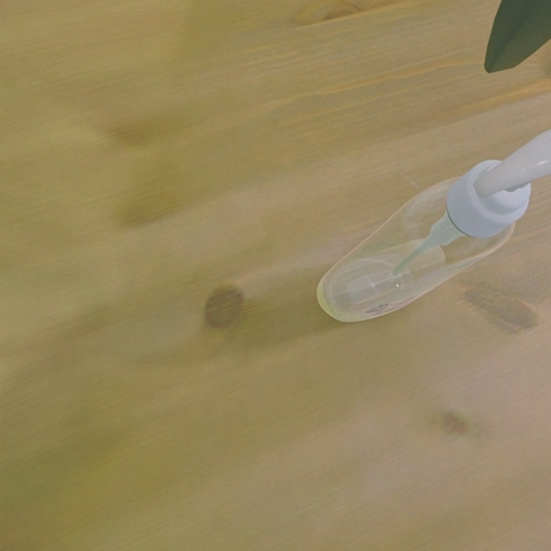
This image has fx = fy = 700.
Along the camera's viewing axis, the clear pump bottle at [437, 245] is 29.3 centimeters out.
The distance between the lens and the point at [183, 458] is 36.6 centimeters.
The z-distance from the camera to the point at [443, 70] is 46.9 centimeters.
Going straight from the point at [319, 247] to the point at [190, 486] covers 15.3 centimeters.
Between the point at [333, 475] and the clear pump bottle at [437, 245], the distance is 15.4 centimeters.
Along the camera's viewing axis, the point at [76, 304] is 37.6 centimeters out.
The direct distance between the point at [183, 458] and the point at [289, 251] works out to 13.0 centimeters.
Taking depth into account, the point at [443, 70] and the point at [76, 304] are 28.2 centimeters apart.
